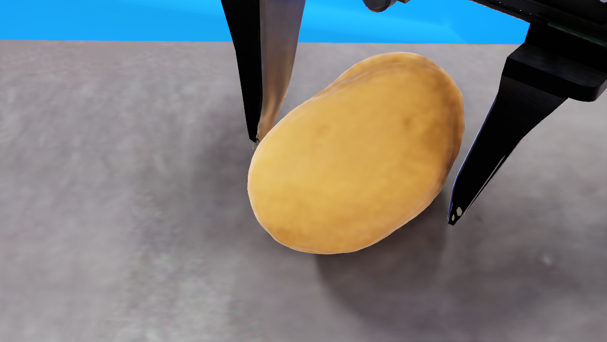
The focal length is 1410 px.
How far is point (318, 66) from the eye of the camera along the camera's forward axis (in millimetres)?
561

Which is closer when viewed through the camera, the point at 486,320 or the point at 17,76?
the point at 486,320

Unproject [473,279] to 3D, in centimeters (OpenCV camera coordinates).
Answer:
(6.0, 3.8, 50.0)

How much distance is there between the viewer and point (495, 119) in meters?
0.453

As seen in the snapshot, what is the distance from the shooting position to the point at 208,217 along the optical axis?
0.520 metres

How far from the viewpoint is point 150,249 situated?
20.20 inches

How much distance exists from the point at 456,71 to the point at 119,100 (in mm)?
133

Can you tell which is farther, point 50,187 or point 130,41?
point 130,41

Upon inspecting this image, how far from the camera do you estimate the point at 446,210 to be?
20.40 inches

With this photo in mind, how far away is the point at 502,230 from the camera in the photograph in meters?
0.512

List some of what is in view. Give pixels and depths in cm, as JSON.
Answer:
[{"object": "orange brown potato", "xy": [352, 183], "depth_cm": 45.9}]

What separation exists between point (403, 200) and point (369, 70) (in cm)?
5.2

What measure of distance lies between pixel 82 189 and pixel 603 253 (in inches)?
7.61

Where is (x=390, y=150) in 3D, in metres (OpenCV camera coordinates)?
(0.029, -0.007, 0.464)

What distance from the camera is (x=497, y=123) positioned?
0.453 metres

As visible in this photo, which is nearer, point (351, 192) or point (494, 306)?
point (351, 192)

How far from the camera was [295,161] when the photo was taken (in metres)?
0.463

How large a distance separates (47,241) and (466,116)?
0.165 m
